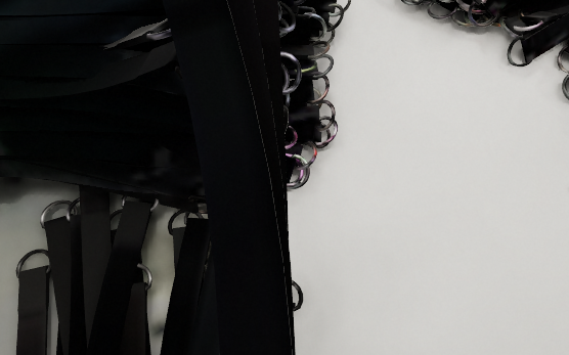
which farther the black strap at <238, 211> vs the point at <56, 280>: The point at <56, 280>
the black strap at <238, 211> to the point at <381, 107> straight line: 0.21 metres
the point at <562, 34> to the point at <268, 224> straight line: 0.33 metres
